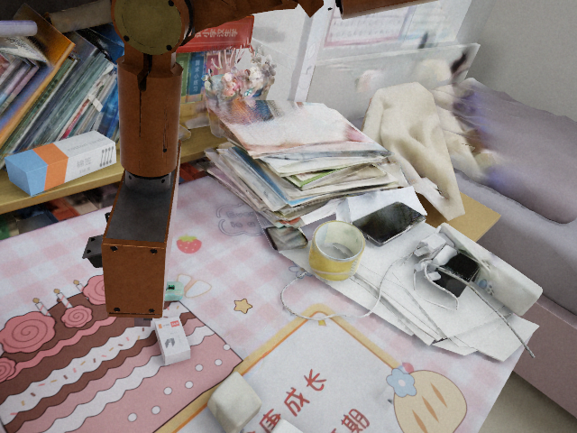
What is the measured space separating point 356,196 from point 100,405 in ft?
1.672

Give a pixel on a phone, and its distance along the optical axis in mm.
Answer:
(388,224), 730 mm

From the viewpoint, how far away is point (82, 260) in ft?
1.815

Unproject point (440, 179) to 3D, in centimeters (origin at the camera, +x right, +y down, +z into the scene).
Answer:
(37.9, -9.3, 102.8)

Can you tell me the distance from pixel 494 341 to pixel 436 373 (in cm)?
12.0

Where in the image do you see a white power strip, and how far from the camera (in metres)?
(512, 287), 0.621 metres

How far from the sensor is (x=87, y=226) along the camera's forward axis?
23.77 inches

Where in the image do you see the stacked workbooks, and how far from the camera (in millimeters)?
(265, 125), 712 millimeters

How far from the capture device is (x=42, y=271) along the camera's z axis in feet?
1.721

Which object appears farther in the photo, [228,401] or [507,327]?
[507,327]

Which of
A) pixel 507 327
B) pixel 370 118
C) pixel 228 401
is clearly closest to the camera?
pixel 228 401

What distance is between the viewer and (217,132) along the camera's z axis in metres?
0.804

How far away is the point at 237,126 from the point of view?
0.693 metres

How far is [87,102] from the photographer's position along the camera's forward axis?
62.9cm

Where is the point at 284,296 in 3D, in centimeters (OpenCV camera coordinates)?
(-0.6, 11.2, 58.1)

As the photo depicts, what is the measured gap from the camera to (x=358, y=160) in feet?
2.320

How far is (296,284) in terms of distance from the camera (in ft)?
1.980

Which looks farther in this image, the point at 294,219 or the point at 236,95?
the point at 236,95

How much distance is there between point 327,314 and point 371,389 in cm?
11.5

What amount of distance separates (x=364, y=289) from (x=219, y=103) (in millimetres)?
425

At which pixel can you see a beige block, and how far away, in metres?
[234, 404], 0.417 metres
